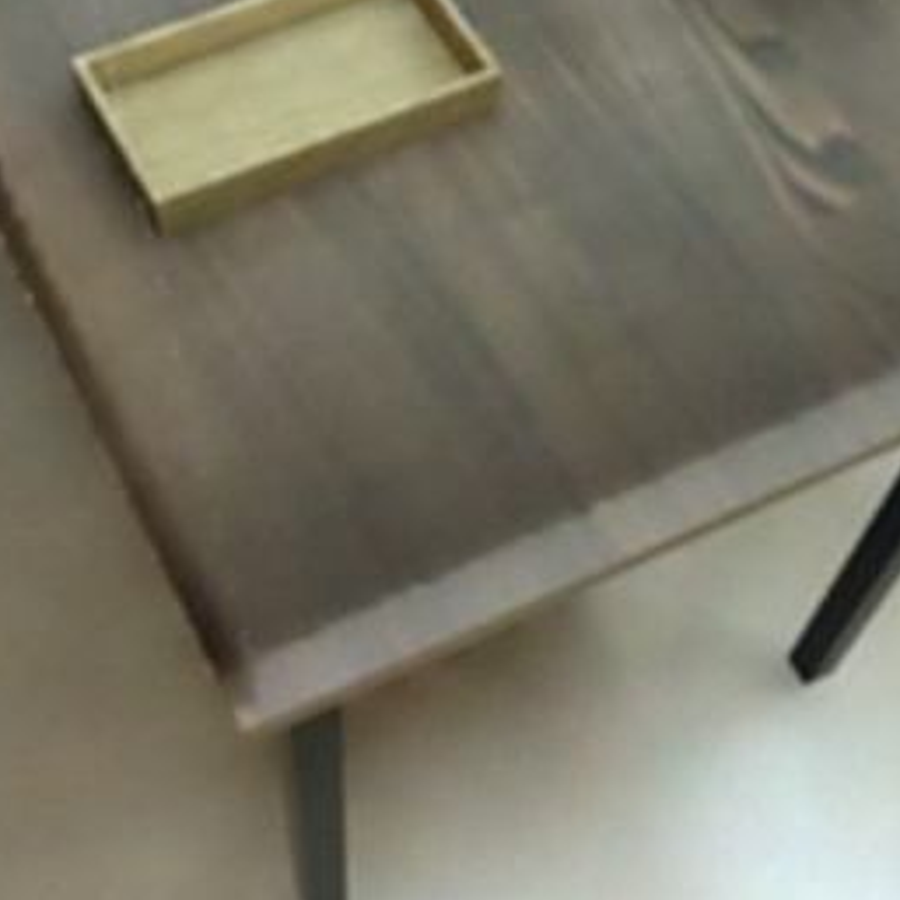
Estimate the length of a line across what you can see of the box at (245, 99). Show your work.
Actual size ≈ 31.1 cm
Endpoints: (112, 151), (469, 14)
Size in pixels = √((469 - 112)² + (151 - 14)²) = 382 px
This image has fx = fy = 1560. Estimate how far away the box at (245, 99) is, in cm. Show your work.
Distance from the camera = focal length × actual size / size in pixels = 1560 × 31.1 / 382 = 127.0 cm
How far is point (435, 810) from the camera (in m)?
1.800
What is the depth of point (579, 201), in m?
1.236
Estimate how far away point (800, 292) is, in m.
1.208
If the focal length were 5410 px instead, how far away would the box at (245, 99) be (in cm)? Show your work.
Distance from the camera = focal length × actual size / size in pixels = 5410 × 31.1 / 382 = 440.4 cm
